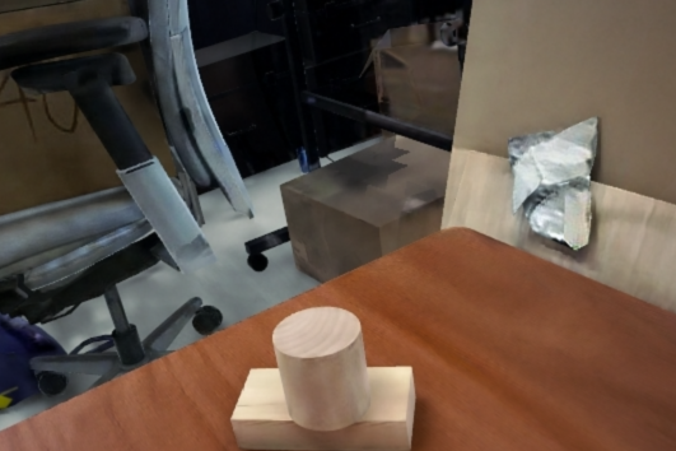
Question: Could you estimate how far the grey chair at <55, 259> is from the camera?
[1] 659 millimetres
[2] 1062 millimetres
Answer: 2

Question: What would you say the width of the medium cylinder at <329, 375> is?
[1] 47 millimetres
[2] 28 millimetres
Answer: 2

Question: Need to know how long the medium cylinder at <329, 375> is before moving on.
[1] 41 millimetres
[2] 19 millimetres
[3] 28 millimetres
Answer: 1

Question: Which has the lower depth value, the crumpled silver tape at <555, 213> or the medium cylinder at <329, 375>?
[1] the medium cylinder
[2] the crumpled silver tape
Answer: 1

